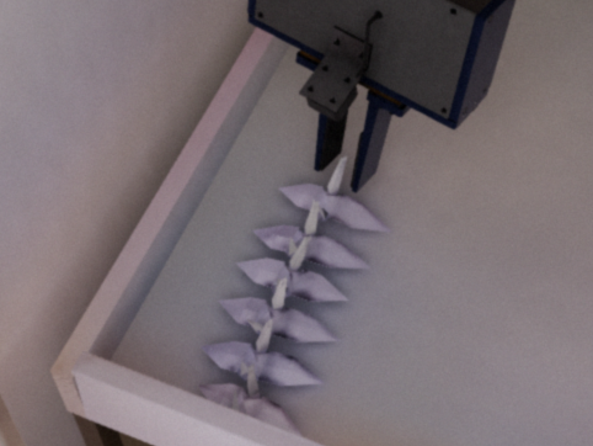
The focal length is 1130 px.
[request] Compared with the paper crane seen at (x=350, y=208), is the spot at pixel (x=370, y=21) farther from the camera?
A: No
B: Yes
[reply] A
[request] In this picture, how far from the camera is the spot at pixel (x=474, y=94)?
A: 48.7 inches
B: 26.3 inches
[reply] B
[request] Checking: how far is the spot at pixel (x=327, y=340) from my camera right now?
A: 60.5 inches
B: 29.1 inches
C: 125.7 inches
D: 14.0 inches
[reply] B
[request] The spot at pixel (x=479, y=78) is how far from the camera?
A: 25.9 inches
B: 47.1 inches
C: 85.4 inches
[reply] A
